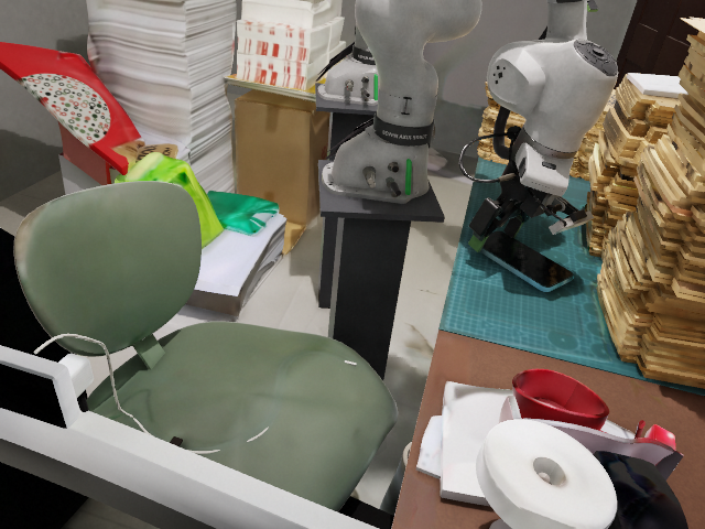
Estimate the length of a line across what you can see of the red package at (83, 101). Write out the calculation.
True size ≈ 54.0 cm
Endpoints: (20, 44), (137, 150)
Apparent size = √((137 - 20)² + (150 - 44)²) = 158 px
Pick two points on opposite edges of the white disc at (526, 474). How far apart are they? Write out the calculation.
True size ≈ 11.3 cm
Endpoints: (475, 474), (607, 474)
Apparent size = 607 - 475 = 132 px
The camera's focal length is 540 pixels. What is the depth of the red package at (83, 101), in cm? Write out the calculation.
Distance from the camera = focal length × true size / apparent size = 540 × 54.0 / 158 = 184.6 cm
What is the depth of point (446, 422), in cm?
59.8
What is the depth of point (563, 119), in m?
0.734
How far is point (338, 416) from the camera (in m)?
0.946
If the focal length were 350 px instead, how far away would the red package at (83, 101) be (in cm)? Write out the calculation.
Distance from the camera = focal length × true size / apparent size = 350 × 54.0 / 158 = 119.6 cm
